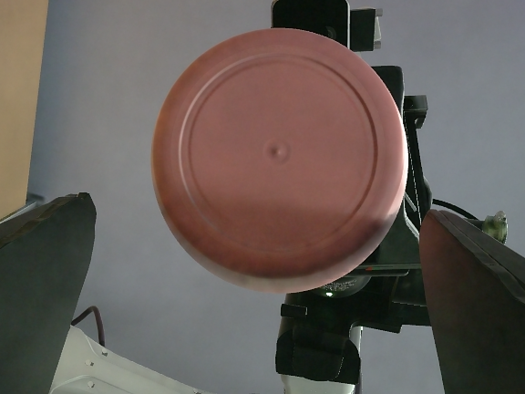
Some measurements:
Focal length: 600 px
Give me the width of the red cup @ <326, 161>, please. [millimetres] Just the number.
54
How far off is the red cup @ <326, 161> from whoever took this picture (millimetres)? Just the number.
124
